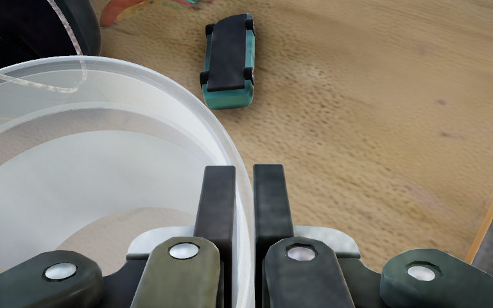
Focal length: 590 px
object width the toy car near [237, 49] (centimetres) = 3
